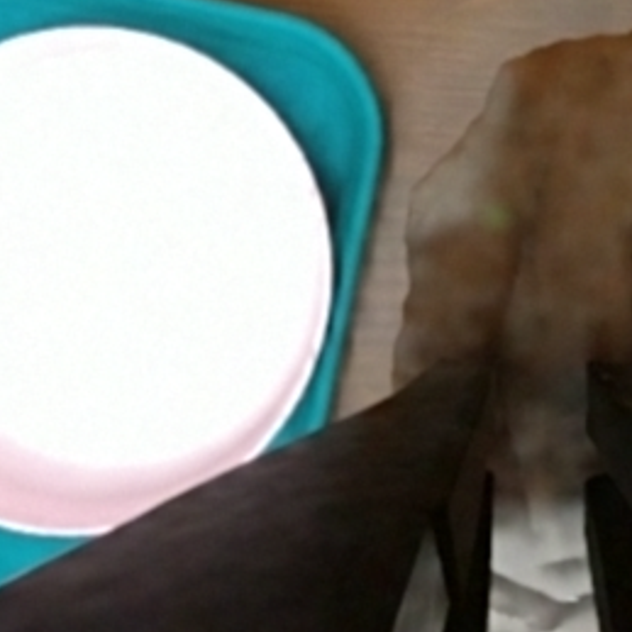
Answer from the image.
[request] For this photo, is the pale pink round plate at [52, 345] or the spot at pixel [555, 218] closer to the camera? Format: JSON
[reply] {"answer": "spot at pixel [555, 218]"}
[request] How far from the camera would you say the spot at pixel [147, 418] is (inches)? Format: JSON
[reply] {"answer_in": 11.2}
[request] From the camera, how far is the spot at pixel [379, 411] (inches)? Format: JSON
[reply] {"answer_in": 2.2}
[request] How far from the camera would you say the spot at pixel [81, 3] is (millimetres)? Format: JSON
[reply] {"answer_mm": 250}
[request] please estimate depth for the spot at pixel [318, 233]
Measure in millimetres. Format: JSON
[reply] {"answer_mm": 243}
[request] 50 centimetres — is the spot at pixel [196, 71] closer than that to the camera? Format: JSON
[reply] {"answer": true}
